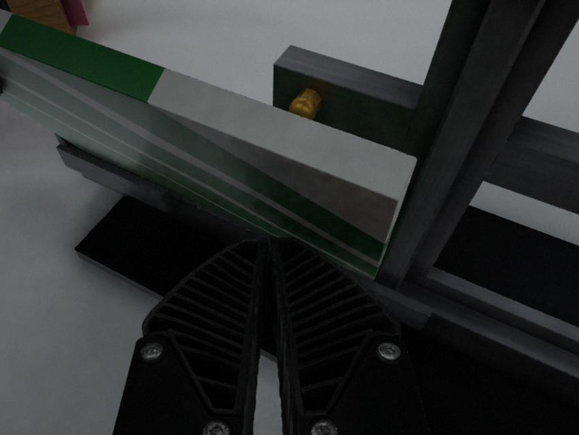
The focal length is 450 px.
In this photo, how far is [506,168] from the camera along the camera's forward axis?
0.122 meters

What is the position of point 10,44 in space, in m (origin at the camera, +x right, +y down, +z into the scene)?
(-0.052, -0.032, 0.081)

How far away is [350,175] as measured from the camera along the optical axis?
6.5cm

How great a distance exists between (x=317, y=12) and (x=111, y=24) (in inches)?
6.32

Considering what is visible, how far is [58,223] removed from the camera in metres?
0.224

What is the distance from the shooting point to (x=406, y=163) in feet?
0.211

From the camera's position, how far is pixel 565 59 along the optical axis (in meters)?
0.328

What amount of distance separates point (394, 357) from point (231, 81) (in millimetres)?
241

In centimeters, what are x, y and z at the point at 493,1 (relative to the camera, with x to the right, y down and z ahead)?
(3.9, -4.1, 8.8)

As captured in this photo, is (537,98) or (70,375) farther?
(537,98)

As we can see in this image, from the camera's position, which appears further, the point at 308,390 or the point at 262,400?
the point at 262,400

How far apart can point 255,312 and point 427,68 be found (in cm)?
26.2

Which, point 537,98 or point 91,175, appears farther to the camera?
point 537,98

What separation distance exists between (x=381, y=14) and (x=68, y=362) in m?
0.326

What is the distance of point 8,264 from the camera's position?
20.9 cm

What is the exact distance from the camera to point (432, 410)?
169 mm

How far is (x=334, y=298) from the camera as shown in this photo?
118mm
